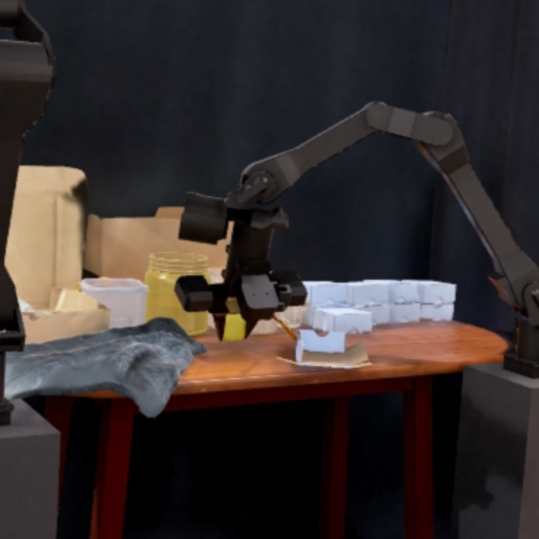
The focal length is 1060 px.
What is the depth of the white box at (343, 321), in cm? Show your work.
True span ≈ 9.8 cm
Edge pixels: (311, 321), (372, 321)
Apparent span = 372 - 311 = 61 px
Distance = focal length * true span / apparent span = 1060 * 9.8 / 61 = 170.3 cm
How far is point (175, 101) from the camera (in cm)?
185.6
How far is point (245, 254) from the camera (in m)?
1.466
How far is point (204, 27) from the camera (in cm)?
186.7
